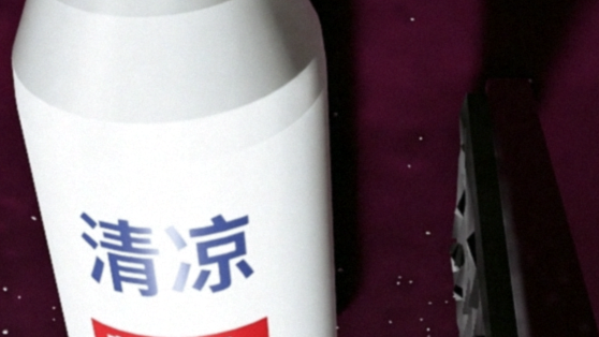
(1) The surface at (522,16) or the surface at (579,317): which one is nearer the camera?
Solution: surface at (579,317)
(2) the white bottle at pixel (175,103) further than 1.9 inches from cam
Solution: yes
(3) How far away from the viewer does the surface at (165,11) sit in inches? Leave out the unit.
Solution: 3.7
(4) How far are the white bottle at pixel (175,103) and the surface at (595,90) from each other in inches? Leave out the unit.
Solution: 2.0
